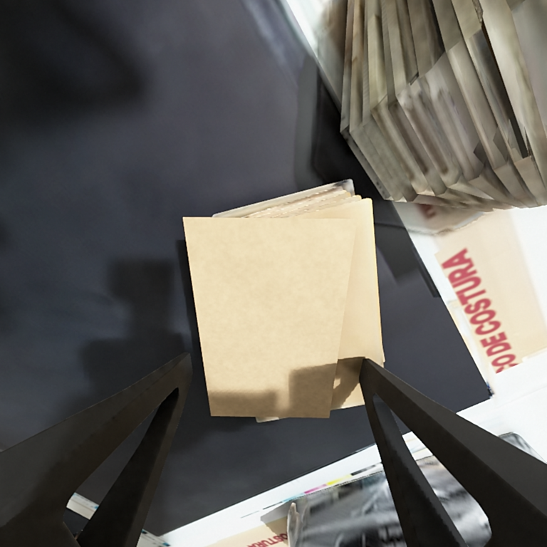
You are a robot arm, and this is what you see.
Find the depth of the brown kraft cards at (297, 273). Answer in cm. Return JSON.
Answer:
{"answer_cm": 8.6}
Which is closer: the spot at (383, 493), the spot at (447, 384)? Return JSON.
Answer:
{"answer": "spot at (447, 384)"}
depth from camera for the spot at (519, 141)
Answer in cm. Return JSON.
Answer:
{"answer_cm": 8.4}
Estimate how far from the lens the spot at (330, 431) is. Answer in cm. Return JSON.
Answer:
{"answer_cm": 18.1}
In three-dimensional space, how far apart are the spot at (383, 493) and the brown kraft cards at (297, 273) (cm)? Return JSON.
Answer:
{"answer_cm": 22.9}
Work out how far the spot at (257, 74) is from the camera's viewpoint. Answer in cm. Return JSON.
Answer:
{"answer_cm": 9.6}
